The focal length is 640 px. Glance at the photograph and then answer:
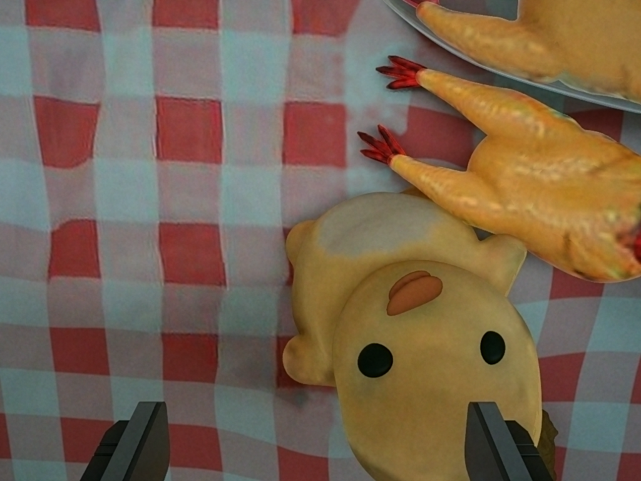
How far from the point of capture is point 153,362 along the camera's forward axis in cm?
45.4

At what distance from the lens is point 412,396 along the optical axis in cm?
25.0

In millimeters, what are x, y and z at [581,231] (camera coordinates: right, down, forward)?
(128, -4, 312)

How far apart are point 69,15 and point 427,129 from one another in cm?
22.9

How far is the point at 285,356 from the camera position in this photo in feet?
1.20

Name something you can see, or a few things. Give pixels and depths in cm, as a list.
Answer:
- yellow rubber chicken [589,229]: 30.9 cm

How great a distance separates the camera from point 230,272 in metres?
0.43

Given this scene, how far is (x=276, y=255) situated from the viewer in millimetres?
429

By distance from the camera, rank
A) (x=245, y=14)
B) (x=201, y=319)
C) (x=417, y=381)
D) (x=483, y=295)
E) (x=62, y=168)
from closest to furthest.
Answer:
(x=417, y=381)
(x=483, y=295)
(x=245, y=14)
(x=62, y=168)
(x=201, y=319)

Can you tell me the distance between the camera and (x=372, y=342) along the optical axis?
0.873ft

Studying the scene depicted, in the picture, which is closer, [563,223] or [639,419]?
[563,223]

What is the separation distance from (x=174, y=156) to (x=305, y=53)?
0.11 meters

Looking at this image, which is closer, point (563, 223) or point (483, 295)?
point (483, 295)

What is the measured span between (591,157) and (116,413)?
36.4 centimetres

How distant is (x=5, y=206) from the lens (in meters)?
0.42

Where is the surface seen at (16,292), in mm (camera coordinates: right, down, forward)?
(-210, 36, 438)

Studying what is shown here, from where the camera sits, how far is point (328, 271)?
0.33m

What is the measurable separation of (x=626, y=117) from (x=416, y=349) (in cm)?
24.2
